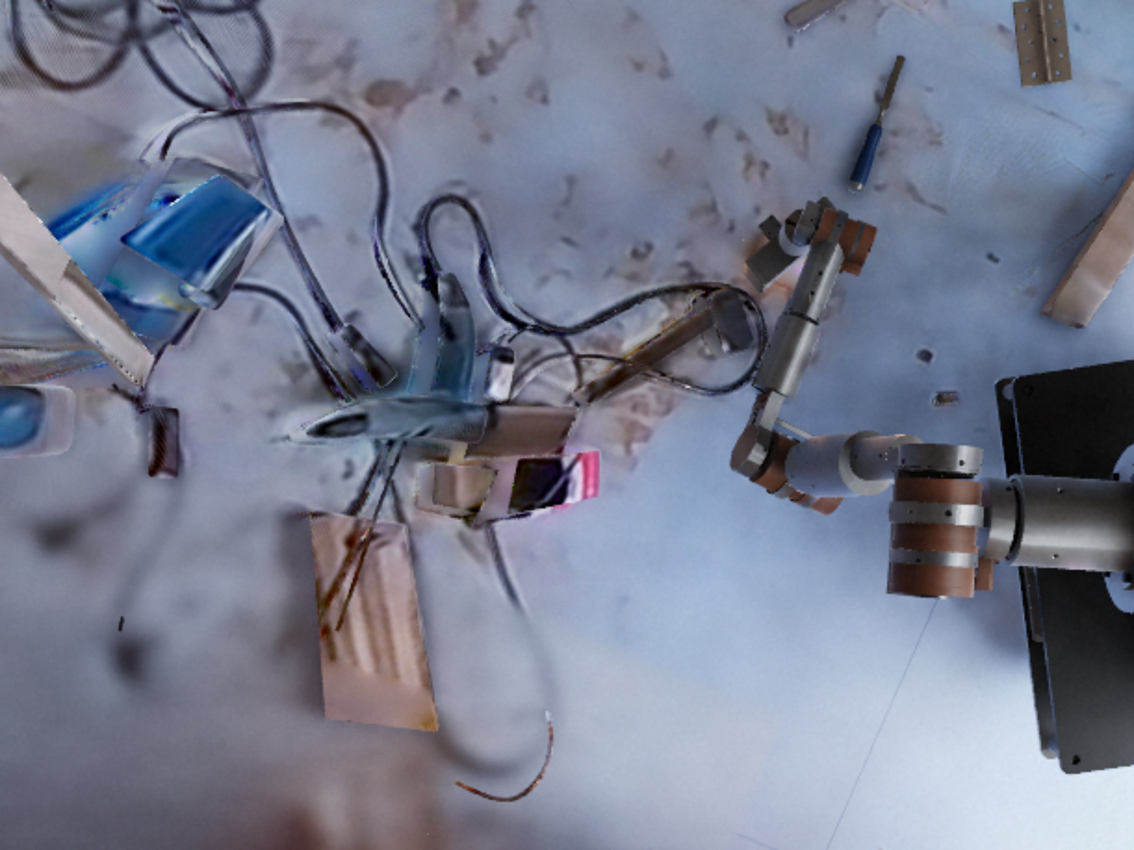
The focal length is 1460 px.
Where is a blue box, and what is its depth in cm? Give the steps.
Location: (173, 266)
Endpoints: (143, 214), (235, 283)
Span in pixels = sqrt((235 - 143)**2 + (283 - 214)**2) = 115 px
Actual span ~ 17.8 cm
Depth = focal length * actual span / span in pixels = 1460 * 17.8 / 115 = 226.0 cm
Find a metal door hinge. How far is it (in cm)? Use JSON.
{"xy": [1038, 30], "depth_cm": 219.0}
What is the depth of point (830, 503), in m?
1.827
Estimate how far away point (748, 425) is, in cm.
182.8
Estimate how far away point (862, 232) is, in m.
1.839
